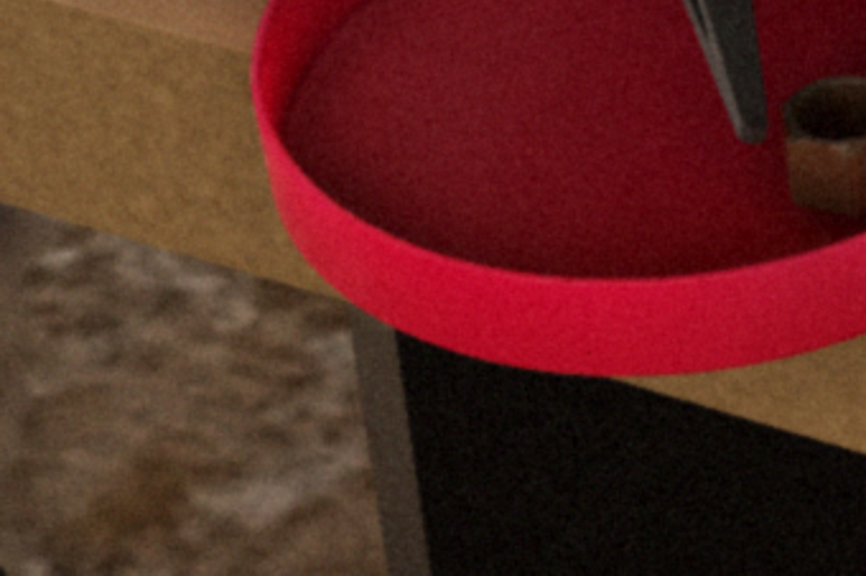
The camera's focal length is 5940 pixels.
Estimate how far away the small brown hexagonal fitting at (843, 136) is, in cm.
86.1
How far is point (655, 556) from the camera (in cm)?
156.0
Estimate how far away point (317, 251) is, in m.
0.826
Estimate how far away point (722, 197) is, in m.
0.836
